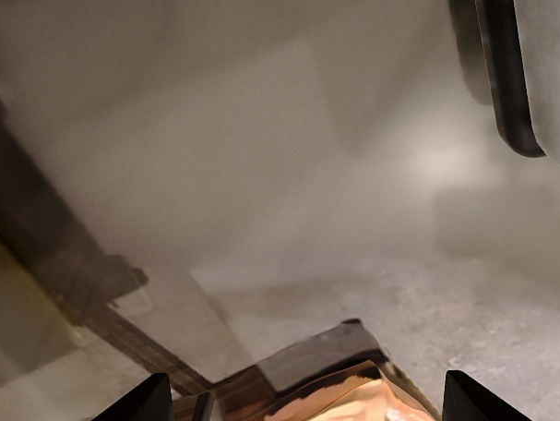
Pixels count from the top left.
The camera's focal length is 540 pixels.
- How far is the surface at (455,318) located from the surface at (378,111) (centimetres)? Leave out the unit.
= 27.4
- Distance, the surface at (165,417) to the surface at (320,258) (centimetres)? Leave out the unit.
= 51.9
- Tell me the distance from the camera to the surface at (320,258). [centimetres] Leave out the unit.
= 62.3
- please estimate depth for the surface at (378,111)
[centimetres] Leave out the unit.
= 54.5
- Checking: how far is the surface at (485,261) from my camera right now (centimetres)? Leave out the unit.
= 61.0
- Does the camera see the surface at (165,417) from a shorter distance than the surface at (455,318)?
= Yes
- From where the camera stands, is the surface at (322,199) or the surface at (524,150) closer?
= surface at (524,150)
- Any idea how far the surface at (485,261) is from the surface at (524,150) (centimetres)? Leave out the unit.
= 19.7
